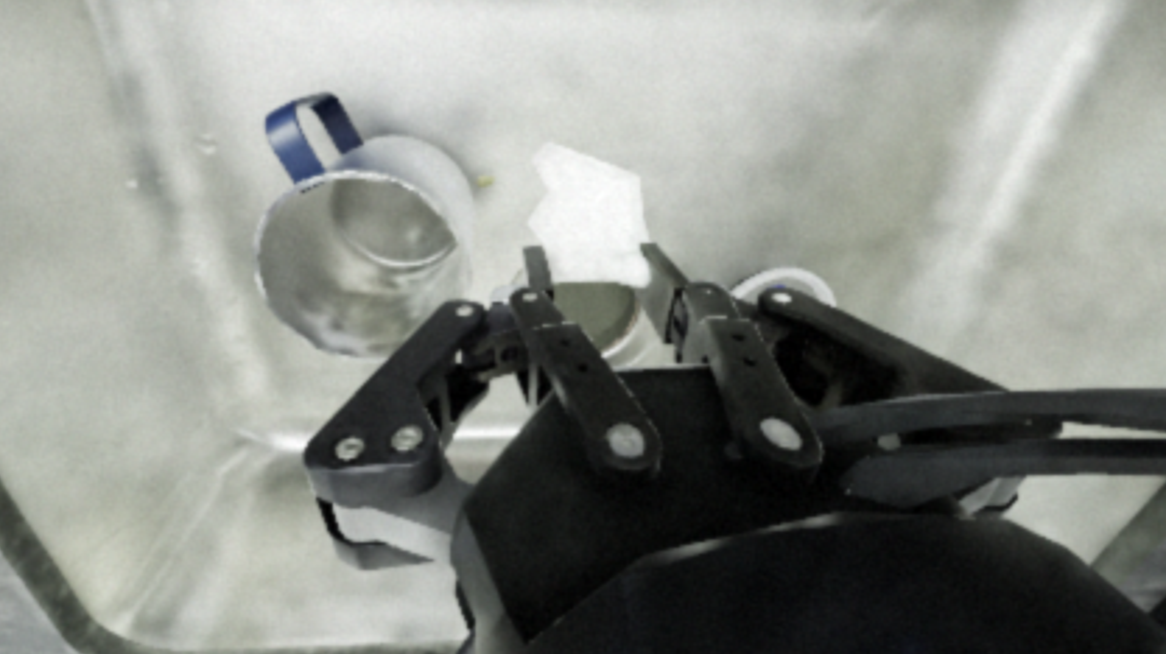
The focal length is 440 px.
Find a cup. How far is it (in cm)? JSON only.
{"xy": [359, 255], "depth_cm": 27.8}
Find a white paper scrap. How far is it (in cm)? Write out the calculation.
Position in the image: (577, 219)
Edge pixels: (587, 281), (592, 159)
Size in the image = √((592 - 587)² + (281 - 159)²) = 122 px
Physical size ≈ 4.8 cm
Depth = focal length · physical size / size in the image = 440 · 4.8 / 122 = 17.3 cm
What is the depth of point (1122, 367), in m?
0.23
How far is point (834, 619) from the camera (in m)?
0.03
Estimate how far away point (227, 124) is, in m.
0.25
